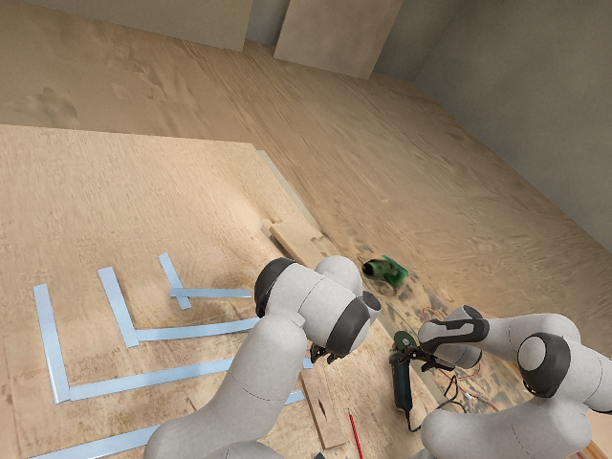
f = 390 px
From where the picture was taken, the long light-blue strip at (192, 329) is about 1.2 m away.
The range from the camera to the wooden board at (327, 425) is 1.2 m.
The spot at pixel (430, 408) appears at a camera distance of 1.4 m.
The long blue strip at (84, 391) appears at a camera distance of 1.0 m.
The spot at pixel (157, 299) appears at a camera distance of 1.3 m.
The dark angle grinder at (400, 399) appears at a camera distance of 1.3 m.
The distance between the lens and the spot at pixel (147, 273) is 1.3 m.
